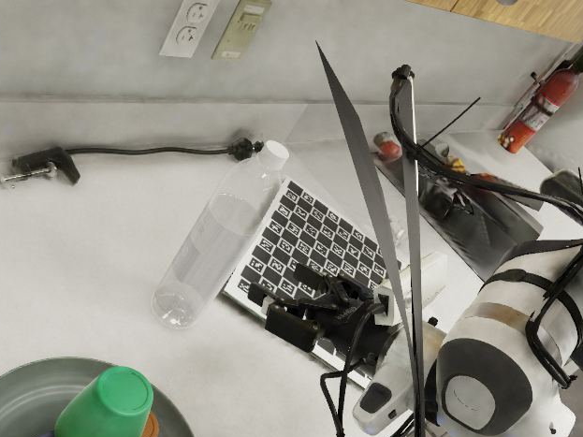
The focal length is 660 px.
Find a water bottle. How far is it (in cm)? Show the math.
Position in the image: (182, 295)
Edge pixels: (193, 225), (242, 258)
Size in the image = √((242 − 193)² + (258 − 225)²) = 59 px
Physical size ≈ 7.1 cm
Distance from the camera = focal length × physical size / size in the image = 660 × 7.1 / 59 = 79.4 cm
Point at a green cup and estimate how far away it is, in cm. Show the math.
Position in the image: (123, 412)
Edge pixels: (70, 401), (141, 436)
Size in the image = √((141 − 70)² + (436 − 401)²) = 79 px
Physical size ≈ 7.0 cm
Distance from the camera = focal length × physical size / size in the image = 660 × 7.0 / 79 = 58.5 cm
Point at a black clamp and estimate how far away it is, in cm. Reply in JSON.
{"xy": [54, 163], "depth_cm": 94.6}
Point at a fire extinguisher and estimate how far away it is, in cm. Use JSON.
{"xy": [513, 140], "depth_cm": 212.5}
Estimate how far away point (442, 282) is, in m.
0.691
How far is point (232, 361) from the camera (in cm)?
88.7
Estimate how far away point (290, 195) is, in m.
1.211
